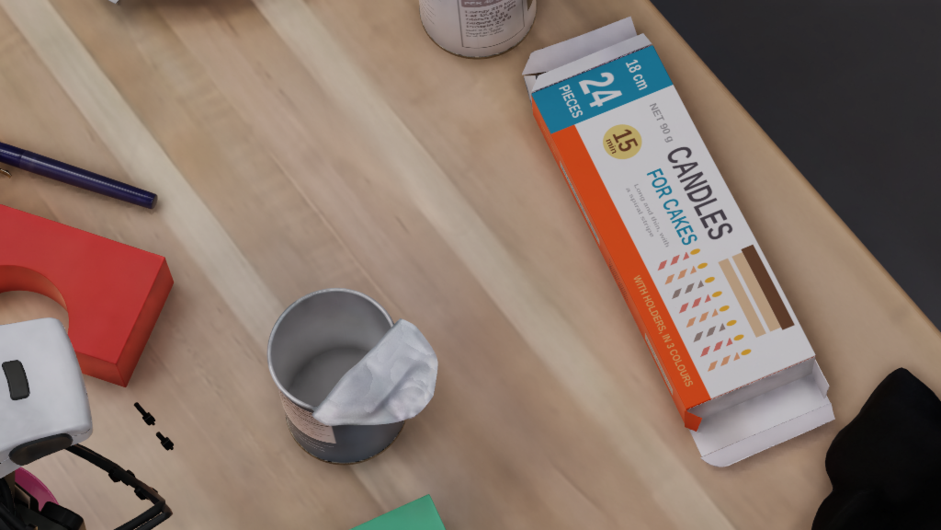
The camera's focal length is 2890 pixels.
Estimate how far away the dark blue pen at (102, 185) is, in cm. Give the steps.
True span ≈ 9.1 cm
Opposite edges: (21, 158), (156, 203)
Apparent span = √((156 − 21)² + (203 − 158)²) = 142 px
Depth = focal length × true span ÷ apparent span = 2890 × 9.1 ÷ 142 = 185.2 cm
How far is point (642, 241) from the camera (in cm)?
173.7
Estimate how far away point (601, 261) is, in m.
1.76
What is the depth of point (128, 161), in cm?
181.0
